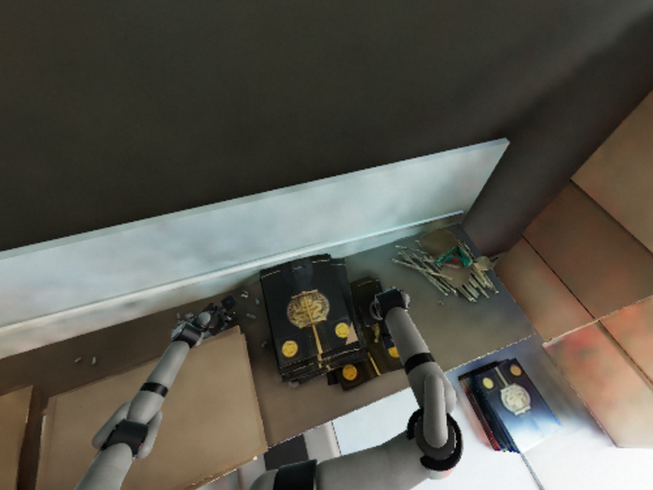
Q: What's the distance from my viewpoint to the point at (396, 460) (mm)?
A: Around 422 millimetres.
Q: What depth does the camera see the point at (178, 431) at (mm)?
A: Around 956 millimetres.
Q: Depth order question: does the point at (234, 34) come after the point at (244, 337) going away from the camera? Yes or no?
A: No.
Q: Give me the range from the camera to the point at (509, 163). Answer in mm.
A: Around 1144 millimetres.
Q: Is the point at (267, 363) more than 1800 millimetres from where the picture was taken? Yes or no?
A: No.
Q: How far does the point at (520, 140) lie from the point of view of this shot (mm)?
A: Around 1033 millimetres.
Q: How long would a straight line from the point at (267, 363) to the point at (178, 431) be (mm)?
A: Around 315 millimetres.
